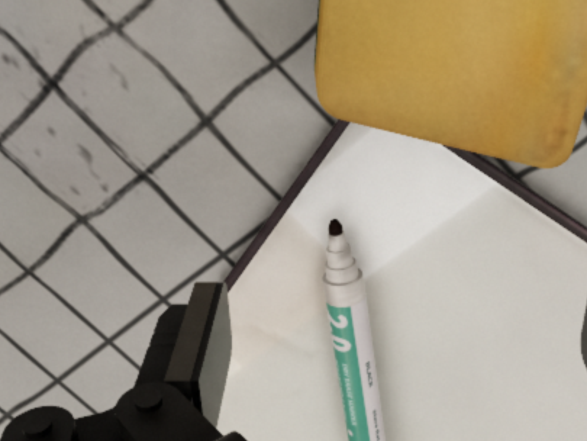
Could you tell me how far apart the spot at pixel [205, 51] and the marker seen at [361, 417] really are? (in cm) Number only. 16.7
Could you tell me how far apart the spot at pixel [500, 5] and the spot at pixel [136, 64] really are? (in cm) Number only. 15.3
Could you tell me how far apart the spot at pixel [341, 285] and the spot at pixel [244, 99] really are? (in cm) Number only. 8.2
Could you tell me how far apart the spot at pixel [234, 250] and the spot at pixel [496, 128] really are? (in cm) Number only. 14.8
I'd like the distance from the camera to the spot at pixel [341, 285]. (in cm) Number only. 30.9
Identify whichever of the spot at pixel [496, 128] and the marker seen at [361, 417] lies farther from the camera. marker seen at [361, 417]
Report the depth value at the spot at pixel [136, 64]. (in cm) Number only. 30.5
